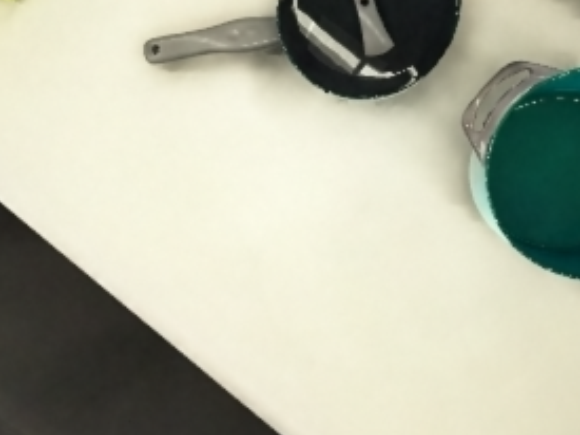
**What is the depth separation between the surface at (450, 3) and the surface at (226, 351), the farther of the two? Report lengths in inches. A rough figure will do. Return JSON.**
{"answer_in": 3}

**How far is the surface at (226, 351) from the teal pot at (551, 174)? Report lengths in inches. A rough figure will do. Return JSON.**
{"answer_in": 10}

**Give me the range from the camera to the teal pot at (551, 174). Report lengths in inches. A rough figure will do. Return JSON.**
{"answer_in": 16}

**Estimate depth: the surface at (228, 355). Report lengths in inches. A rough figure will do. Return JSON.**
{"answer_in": 18}

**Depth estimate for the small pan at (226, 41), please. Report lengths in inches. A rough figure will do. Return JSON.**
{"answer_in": 16}

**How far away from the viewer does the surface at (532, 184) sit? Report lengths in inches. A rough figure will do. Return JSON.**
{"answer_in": 16}

